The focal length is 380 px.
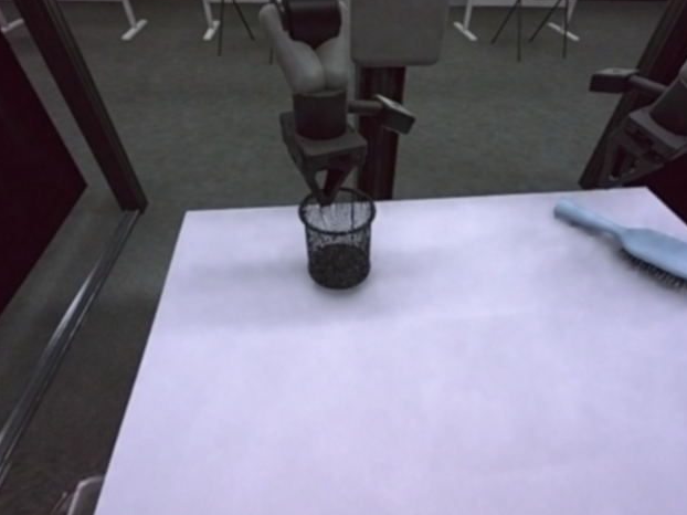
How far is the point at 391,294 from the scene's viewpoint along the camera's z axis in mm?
493

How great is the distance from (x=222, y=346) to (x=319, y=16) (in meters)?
0.351

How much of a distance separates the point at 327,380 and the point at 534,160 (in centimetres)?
197.5

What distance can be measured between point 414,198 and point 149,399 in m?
1.482

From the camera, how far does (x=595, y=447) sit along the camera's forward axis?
0.353 meters

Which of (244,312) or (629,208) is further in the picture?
(629,208)

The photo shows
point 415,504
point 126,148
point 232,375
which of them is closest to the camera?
point 415,504

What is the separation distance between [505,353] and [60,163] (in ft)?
5.564

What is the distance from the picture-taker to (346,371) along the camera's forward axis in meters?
0.415

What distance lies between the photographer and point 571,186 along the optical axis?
1792 mm

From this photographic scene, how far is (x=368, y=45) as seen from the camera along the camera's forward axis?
2.160ft

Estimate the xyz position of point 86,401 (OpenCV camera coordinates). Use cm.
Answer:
(-68.3, 38.6, 106.0)

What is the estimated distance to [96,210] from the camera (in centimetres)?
165.8

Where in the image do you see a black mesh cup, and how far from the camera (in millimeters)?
[329,280], 474 millimeters

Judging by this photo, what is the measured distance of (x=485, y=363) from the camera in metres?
0.420

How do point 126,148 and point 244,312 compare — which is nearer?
point 244,312

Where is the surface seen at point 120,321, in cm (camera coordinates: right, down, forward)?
(-70.0, 20.1, 124.9)

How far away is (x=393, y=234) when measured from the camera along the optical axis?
0.577 meters
